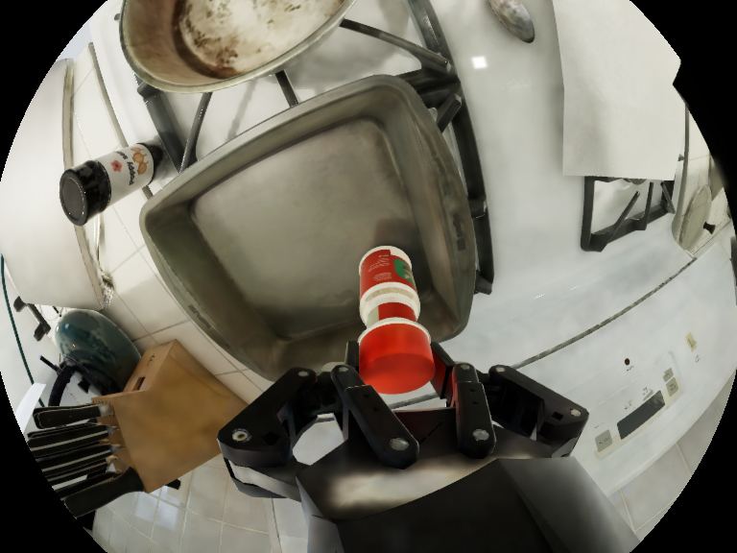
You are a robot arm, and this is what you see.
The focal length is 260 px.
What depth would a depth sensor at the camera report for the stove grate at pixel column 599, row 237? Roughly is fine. approximately 10 inches
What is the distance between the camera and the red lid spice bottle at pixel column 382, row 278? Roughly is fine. approximately 7 inches
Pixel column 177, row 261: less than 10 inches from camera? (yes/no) yes
